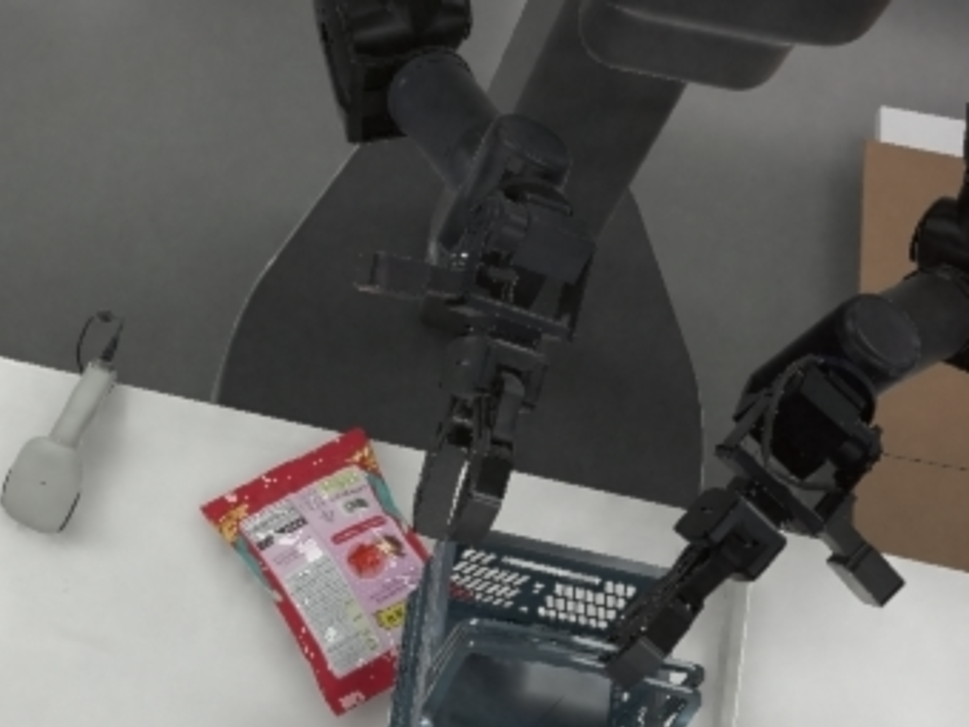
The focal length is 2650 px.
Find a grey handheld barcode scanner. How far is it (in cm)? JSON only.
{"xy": [38, 474], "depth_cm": 238.7}
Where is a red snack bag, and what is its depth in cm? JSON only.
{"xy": [289, 537], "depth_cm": 240.8}
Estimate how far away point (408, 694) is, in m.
2.207
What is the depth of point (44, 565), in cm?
241.9
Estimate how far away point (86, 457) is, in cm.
247.1
